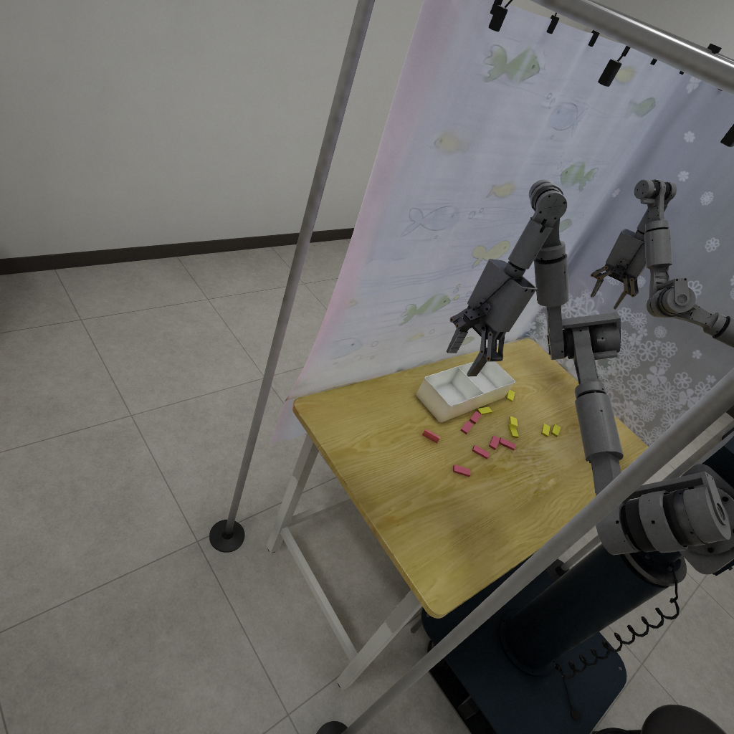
| the spot at pixel 698,540 distance to camera | 0.72 metres |
| the spot at pixel 460,330 camera range | 1.00 metres |
| the spot at pixel 150,584 z distance from camera | 1.61 metres |
| the spot at pixel 175,14 depth (from camera) | 2.07 metres |
| the spot at pixel 524,537 distance from lens | 1.24 metres |
| nearer item, the spot at pixel 183,704 vs the spot at pixel 9,346 | the spot at pixel 183,704 |
